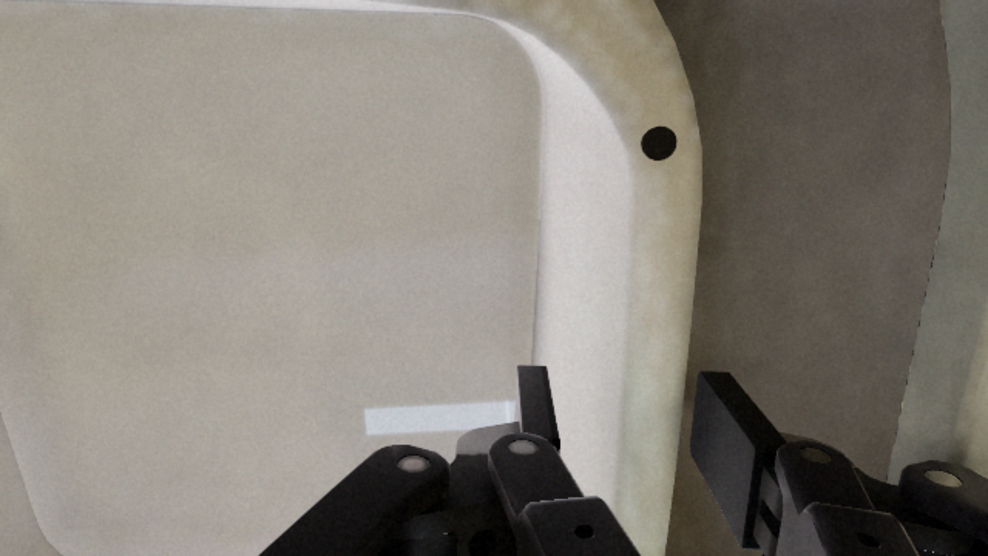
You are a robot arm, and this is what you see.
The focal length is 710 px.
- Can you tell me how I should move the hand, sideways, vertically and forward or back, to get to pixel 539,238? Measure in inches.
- left 0.3 inches, then up 0.3 inches, then forward 6.0 inches
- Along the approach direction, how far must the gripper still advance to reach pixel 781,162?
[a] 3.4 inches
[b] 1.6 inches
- [b] 1.6 inches
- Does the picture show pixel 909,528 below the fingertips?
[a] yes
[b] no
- [a] yes
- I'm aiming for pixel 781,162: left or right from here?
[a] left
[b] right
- [b] right
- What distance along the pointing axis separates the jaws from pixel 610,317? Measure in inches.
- 0.3 inches
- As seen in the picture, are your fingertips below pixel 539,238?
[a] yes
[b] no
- [a] yes
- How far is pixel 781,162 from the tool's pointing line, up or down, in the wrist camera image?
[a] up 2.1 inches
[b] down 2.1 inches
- [a] up 2.1 inches
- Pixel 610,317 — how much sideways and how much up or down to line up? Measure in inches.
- left 0.1 inches, then up 0.8 inches
